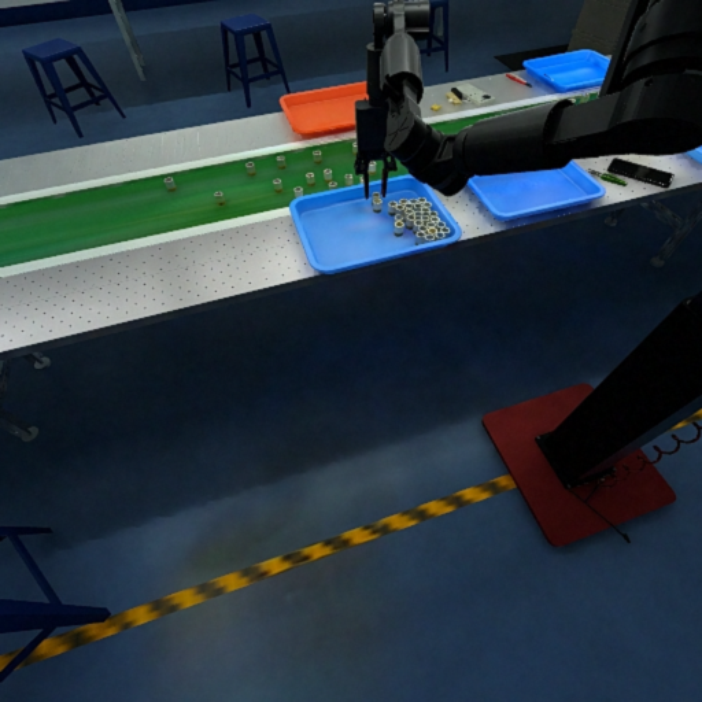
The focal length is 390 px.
Q1. Give me the range from the camera to the blue tray at (579, 69). Reply in plain English.
A1. Somewhere near 5.1 feet.

Q2. Tell which is farther away: the surface at (455, 454) or the black phone at (664, 181). Reply in plain English.
A2. It would be the surface at (455, 454).

Q3. I'm trying to figure out how much farther back the surface at (107, 173) is than the surface at (261, 241). Any idea? Reply in plain English.
A3. The surface at (107, 173) sits 0.7 feet further back.

